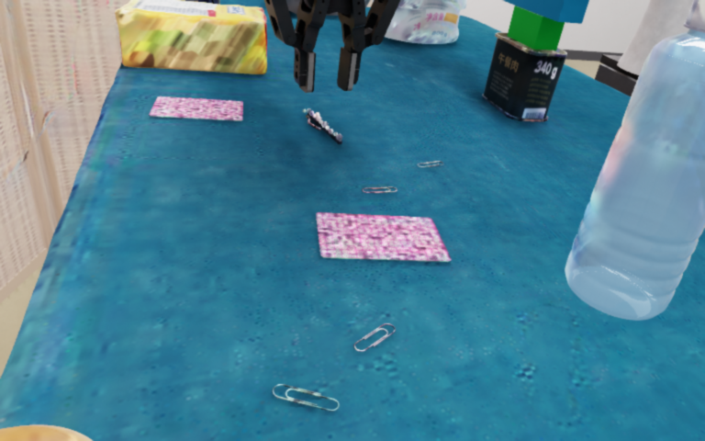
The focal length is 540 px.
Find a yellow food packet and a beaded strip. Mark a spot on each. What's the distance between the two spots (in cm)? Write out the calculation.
Yellow food packet: at (206, 23), depth ≈ 64.1 cm
Beaded strip: at (309, 115), depth ≈ 57.0 cm
Offset across the image ≈ 17.6 cm
Depth offset = 64.1 - 57.0 = 7.1 cm
Distance = sqrt(offset across the image^2 + depth offset^2) = sqrt(17.6^2 + 7.1^2) = 19.0 cm
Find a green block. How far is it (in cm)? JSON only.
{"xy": [531, 28], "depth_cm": 61.7}
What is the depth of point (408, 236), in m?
0.39
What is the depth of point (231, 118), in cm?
54.1
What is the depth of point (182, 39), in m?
0.65
